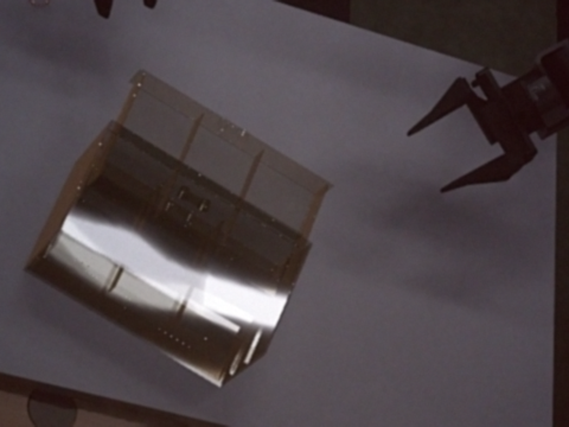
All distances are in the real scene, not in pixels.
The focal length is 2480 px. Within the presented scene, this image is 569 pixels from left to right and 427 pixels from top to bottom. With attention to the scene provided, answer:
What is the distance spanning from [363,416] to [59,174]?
39.7 centimetres

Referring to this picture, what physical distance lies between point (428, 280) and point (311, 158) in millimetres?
181

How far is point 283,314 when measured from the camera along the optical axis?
99.94 inches

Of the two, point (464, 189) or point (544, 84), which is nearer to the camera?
point (544, 84)

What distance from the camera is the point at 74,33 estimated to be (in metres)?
2.55

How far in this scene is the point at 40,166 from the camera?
2.47 metres

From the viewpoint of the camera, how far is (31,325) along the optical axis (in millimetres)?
2400

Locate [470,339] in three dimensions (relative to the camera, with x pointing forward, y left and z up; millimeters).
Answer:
(2635, -197, -134)

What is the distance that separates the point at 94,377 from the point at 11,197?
19.7 centimetres

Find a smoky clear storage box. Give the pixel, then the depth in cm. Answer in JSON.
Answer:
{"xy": [176, 172], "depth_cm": 241.9}

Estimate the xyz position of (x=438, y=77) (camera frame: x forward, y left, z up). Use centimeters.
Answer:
(275.0, -17.0, 15.1)

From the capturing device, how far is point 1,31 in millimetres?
2510

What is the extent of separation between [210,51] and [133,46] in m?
0.09

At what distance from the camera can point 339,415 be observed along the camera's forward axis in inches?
99.35

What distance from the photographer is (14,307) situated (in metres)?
2.40

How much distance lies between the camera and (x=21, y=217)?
244.0 centimetres
